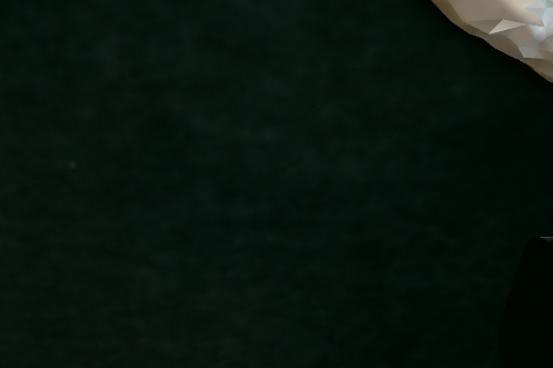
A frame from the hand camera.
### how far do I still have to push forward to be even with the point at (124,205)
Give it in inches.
Around 4.9in.

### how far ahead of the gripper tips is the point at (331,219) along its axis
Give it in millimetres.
Around 125mm.

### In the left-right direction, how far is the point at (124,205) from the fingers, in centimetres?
Left 2.5cm.

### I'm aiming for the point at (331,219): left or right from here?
Right.

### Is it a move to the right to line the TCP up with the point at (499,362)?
Yep.

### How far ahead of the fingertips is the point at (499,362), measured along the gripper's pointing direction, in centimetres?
Around 12.3cm.

